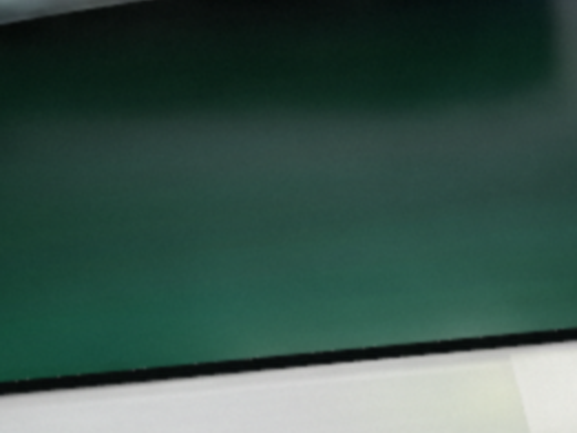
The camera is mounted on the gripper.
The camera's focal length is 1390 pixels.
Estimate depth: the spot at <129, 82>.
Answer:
498 mm
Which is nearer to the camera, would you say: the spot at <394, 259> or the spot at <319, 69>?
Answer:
the spot at <394, 259>
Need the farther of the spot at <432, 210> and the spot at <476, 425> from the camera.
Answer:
the spot at <432, 210>
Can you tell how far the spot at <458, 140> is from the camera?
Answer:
466 mm
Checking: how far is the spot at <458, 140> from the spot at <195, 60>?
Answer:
102 mm
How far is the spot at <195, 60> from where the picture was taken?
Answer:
504 mm
